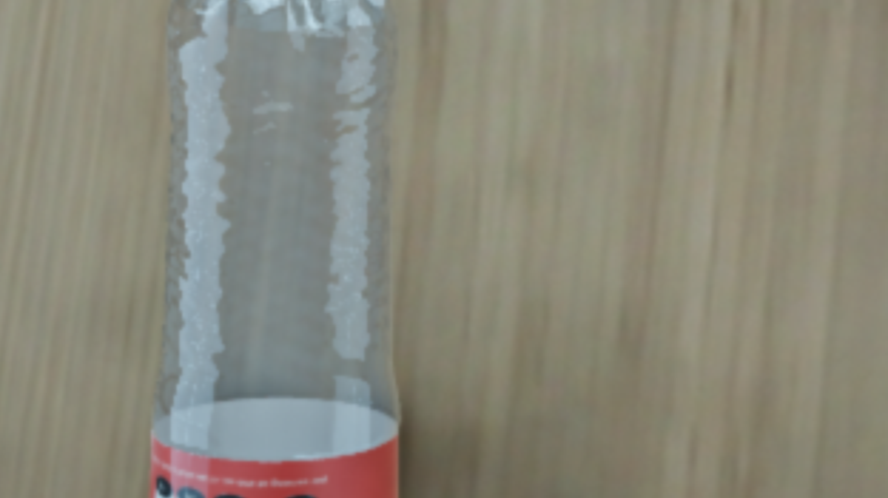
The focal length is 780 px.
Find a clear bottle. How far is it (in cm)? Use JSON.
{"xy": [271, 419], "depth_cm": 17.6}
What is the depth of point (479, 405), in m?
0.22
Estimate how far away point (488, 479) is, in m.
0.22
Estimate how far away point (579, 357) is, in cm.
21.7
